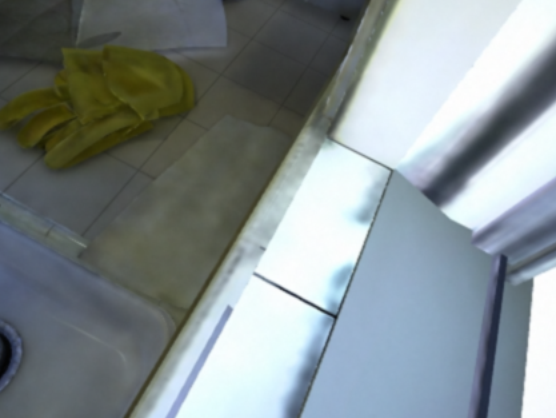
Operator: I want to know how far the paper towel seen at x=144, y=20 is from the camera.
Robot: 24.7 inches
Operator: Distance from camera to the point at x=227, y=147 minus distance to the point at x=507, y=52: what is it?
Robot: 15.1 inches
Operator: Find the distance between the yellow gloves seen at x=98, y=94 and the camera.
Robot: 19.7 inches
Operator: camera to the point at x=90, y=339 distance pls
Robot: 22.4 inches
Operator: What's farther from the viewpoint: the point at x=223, y=349 or the point at x=391, y=99?
Robot: the point at x=391, y=99
Operator: Which is the far one, the point at x=106, y=377 or the point at x=363, y=247?
Robot: the point at x=106, y=377
Operator: How far does the point at x=90, y=339 sit from the paper towel seen at x=144, y=20?
Robot: 19.5 inches
